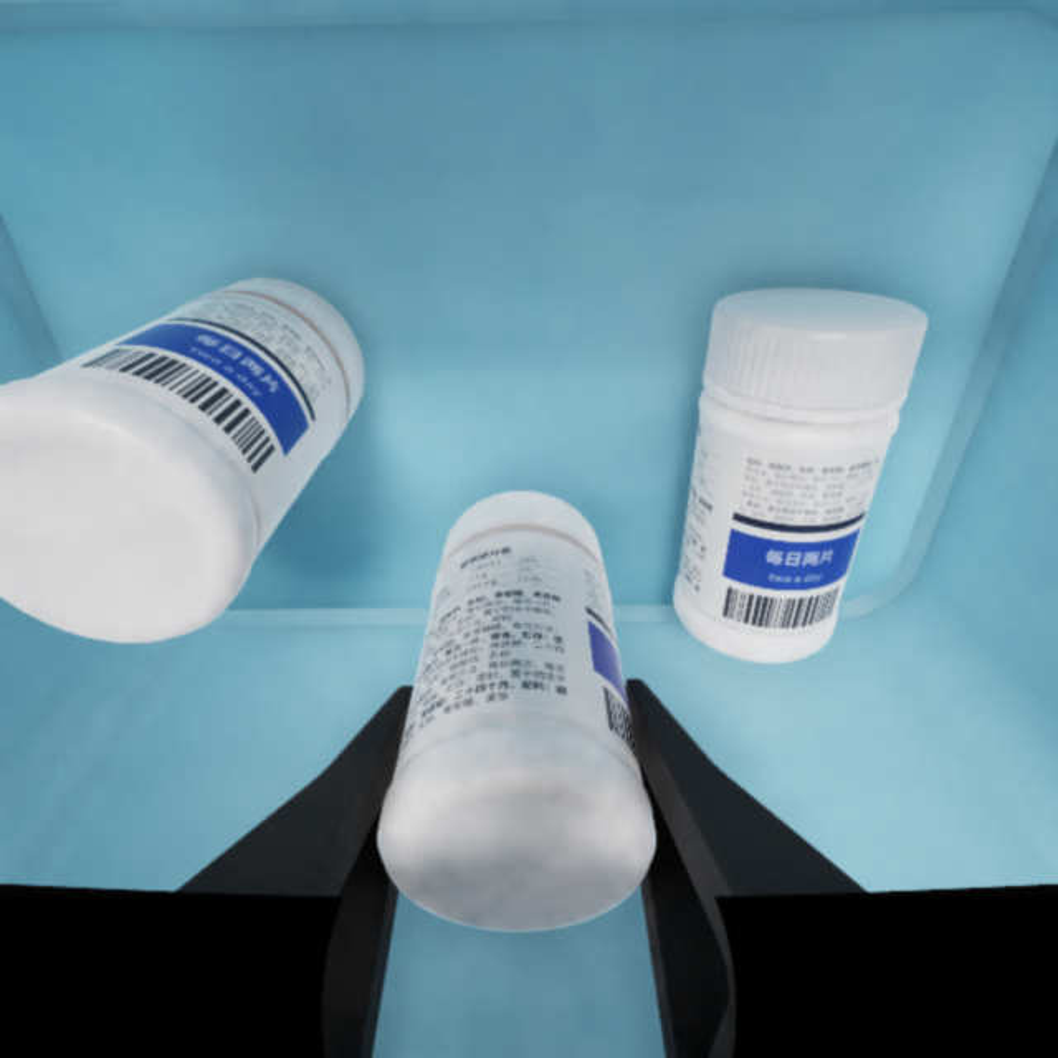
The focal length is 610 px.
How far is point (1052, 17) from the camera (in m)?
0.126
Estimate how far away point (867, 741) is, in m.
0.170
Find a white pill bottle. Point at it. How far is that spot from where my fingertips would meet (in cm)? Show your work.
Where the fingertips would meet: pixel (520, 704), depth: about 12.9 cm
White pill bottle: pixel (548, 786), depth: about 8.7 cm
Forward = object depth - fingertip depth = 8.7 - 12.9 = -4.2 cm
Right of the fingertips: about 0.5 cm
Down from the fingertips: about -0.1 cm
Distance = sqrt(forward^2 + right^2 + down^2) = sqrt((-4.2)^2 + 0.5^2 + (-0.1)^2) = 4.2 cm
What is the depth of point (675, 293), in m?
0.156
